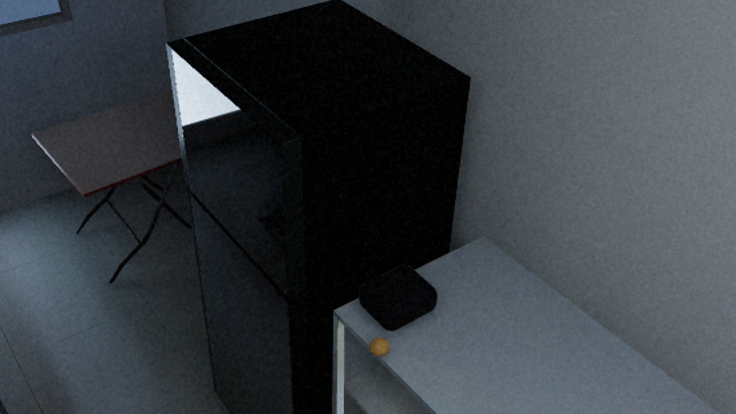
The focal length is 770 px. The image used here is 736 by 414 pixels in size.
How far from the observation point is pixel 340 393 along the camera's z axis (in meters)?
2.004

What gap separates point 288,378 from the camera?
2.416 meters

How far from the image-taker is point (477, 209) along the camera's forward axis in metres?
2.504

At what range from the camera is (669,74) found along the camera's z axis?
1.736 m

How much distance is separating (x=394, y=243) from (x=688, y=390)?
91.0 cm

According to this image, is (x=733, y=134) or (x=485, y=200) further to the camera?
(x=485, y=200)

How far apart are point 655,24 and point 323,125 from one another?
0.815 m

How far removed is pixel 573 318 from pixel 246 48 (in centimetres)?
122.8

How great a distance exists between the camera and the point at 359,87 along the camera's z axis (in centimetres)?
209.5

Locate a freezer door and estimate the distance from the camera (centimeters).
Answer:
(230, 152), 214.7 centimeters

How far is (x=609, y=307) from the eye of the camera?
216.0cm

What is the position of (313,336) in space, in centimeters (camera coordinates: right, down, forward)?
(-16.4, 39.4, 234.8)

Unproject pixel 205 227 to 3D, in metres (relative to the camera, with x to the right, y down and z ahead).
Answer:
(-0.539, 0.066, 2.566)

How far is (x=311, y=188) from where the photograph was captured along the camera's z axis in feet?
6.576

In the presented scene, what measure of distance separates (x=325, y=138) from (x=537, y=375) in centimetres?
83.9

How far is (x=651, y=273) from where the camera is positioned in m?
1.991

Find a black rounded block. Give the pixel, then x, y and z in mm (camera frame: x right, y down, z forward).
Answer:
[394,299], at (72, 254, 2128)

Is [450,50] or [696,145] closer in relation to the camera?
[696,145]

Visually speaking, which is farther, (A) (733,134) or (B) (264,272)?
(B) (264,272)
